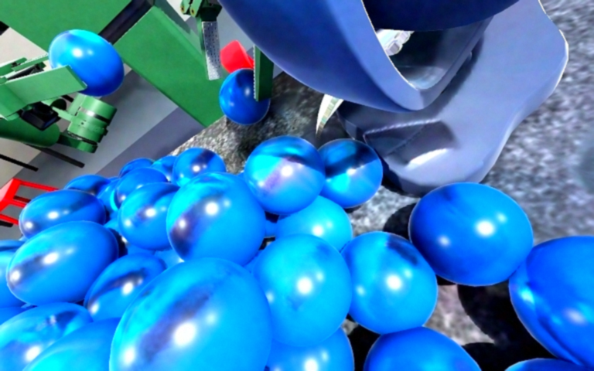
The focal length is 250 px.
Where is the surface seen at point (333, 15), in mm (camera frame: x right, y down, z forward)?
(11, -49, 71)

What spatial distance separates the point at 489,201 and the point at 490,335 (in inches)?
3.34

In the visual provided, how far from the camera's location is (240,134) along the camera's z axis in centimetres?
36.2

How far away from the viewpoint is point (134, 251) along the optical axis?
24.5cm

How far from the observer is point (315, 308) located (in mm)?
123

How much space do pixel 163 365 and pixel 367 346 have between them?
0.143 metres

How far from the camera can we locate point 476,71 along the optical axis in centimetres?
19.9

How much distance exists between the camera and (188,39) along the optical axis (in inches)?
22.56

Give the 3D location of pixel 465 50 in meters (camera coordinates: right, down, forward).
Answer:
(0.118, -0.094, 0.172)

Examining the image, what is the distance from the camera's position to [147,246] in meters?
0.217

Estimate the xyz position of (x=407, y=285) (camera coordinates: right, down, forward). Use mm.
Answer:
(60, 55, 135)

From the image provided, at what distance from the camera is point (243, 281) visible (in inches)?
4.46

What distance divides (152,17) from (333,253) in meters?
0.621

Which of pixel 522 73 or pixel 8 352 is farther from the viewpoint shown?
pixel 522 73

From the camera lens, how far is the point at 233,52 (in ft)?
4.035

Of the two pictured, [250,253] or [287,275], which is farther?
[250,253]

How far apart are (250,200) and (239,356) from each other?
0.091m

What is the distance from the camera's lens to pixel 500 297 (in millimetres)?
154

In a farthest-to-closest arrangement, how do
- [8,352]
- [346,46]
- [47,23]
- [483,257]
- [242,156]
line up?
1. [47,23]
2. [242,156]
3. [8,352]
4. [483,257]
5. [346,46]

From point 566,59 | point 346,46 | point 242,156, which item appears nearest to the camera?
point 346,46

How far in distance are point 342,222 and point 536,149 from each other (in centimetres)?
15.1

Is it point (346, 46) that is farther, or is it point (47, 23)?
point (47, 23)

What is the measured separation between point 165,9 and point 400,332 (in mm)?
713
